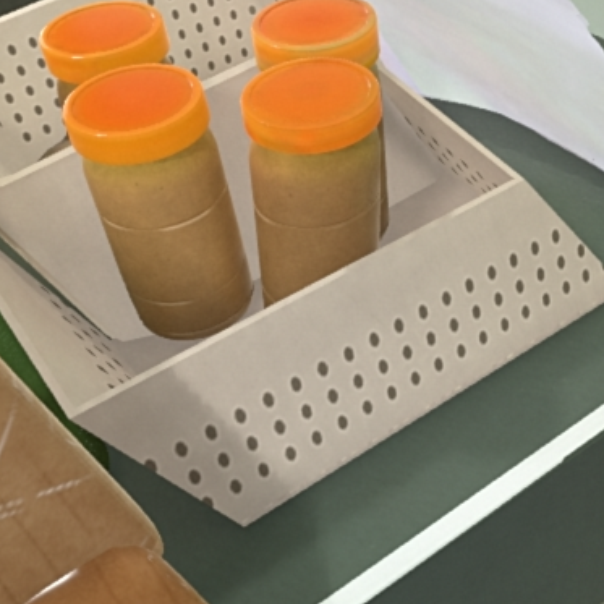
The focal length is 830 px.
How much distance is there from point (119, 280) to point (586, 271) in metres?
0.26

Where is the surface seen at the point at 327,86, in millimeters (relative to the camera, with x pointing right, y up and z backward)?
(13, 97, -394)

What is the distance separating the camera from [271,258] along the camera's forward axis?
426 mm

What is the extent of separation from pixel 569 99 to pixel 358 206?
257mm

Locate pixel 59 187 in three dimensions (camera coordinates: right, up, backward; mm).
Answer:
(-121, 56, -446)

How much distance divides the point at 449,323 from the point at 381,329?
0.132 feet

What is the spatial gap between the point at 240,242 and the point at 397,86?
5.00 inches

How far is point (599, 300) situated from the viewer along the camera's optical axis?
0.46 metres

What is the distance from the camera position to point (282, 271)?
0.42 meters

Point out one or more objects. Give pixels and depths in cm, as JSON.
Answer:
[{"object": "white plastic bag", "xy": [481, 15], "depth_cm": 65.6}, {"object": "jar", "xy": [146, 183], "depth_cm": 40.6}]

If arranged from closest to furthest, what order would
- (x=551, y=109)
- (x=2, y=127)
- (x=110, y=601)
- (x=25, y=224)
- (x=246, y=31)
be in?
1. (x=110, y=601)
2. (x=25, y=224)
3. (x=551, y=109)
4. (x=2, y=127)
5. (x=246, y=31)

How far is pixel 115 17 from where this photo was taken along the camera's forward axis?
1.542 ft

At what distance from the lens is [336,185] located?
389mm

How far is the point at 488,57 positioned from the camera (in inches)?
24.26

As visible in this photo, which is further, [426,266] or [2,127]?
[2,127]

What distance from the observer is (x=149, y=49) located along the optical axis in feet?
1.48

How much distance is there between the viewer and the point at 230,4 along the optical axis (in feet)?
2.22

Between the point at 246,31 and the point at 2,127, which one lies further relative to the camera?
the point at 246,31
